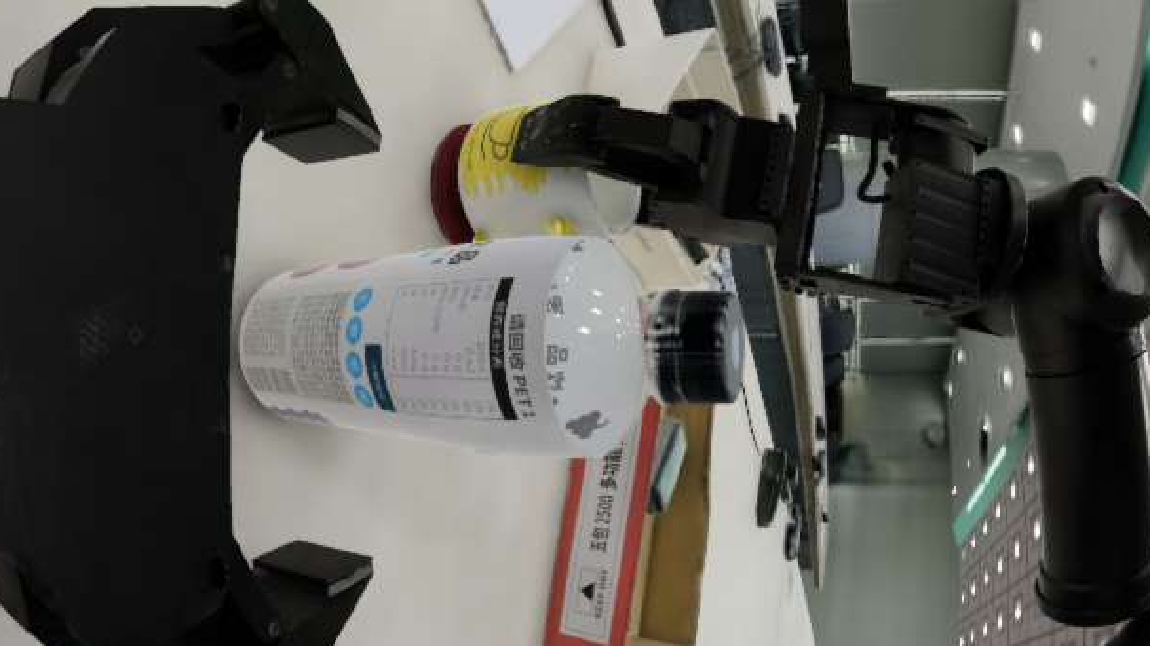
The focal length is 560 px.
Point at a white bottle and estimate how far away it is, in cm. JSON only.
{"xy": [569, 335], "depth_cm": 13.3}
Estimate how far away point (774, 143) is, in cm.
25.6
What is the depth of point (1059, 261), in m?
0.20
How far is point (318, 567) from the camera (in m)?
0.12
